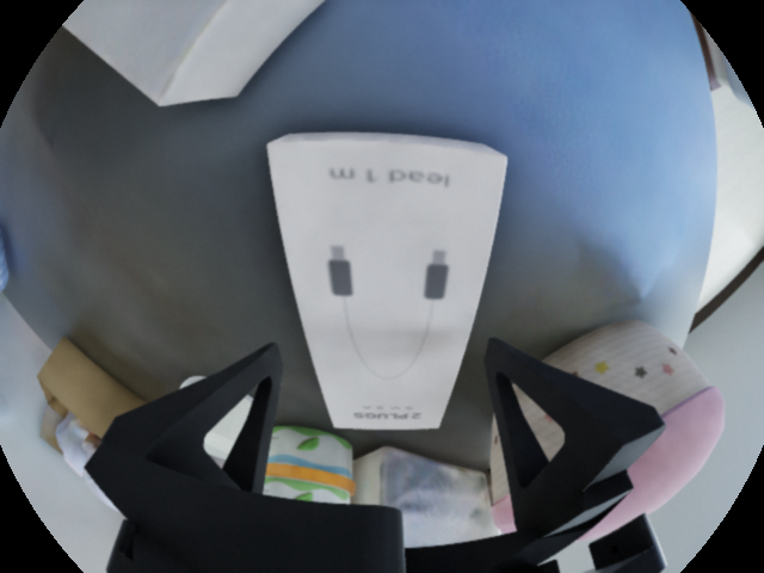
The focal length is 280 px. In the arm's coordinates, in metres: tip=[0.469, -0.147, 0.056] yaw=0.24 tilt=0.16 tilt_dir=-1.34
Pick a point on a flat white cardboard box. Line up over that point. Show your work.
Flat white cardboard box: at (365, 324)
Where the gripper would land: (383, 338)
Error right in the image ~ -0.007 m
Error up in the image ~ 0.009 m
Image right, in the arm's axes = (cos(yaw), sin(yaw)) = (cos(0.24), sin(0.24)) = (0.971, 0.238)
Image up, in the arm's axes = (-sin(yaw), cos(yaw)) = (-0.238, 0.971)
Move = error right * image right + error up * image up = -0.007 * (0.971, 0.238) + 0.009 * (-0.238, 0.971) = (-0.009, 0.007) m
New position = tip + move = (0.469, -0.147) + (-0.009, 0.007) = (0.460, -0.140) m
Length of the move = sqrt((-0.009)**2 + 0.007**2) = 0.011 m
Already lined up (within 0.02 m)? 0.011 < 0.02, so yes
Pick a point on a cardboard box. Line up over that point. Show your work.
Cardboard box: at (86, 384)
Where the gripper would land: (383, 338)
Error right in the image ~ -0.328 m
Error up in the image ~ -0.091 m
Image right, in the arm's axes = (cos(yaw), sin(yaw)) = (cos(0.24), sin(0.24)) = (0.971, 0.238)
Image up, in the arm's axes = (-sin(yaw), cos(yaw)) = (-0.238, 0.971)
Move = error right * image right + error up * image up = -0.328 * (0.971, 0.238) + (-0.091) * (-0.238, 0.971) = (-0.297, -0.166) m
New position = tip + move = (0.469, -0.147) + (-0.297, -0.166) = (0.172, -0.313) m
Length of the move = sqrt((-0.297)**2 + (-0.166)**2) = 0.340 m
Already lined up (within 0.02 m)? 0.340 >= 0.02, so no
